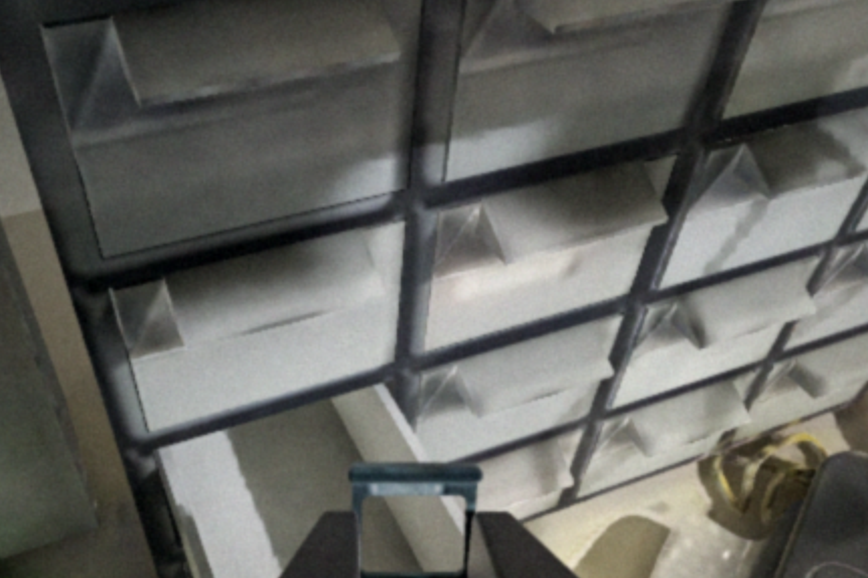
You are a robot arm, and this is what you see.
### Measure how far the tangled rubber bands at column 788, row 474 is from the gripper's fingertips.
16.7 centimetres.

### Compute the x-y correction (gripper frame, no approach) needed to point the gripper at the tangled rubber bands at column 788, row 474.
Right 11.4 centimetres; down 6.2 centimetres.

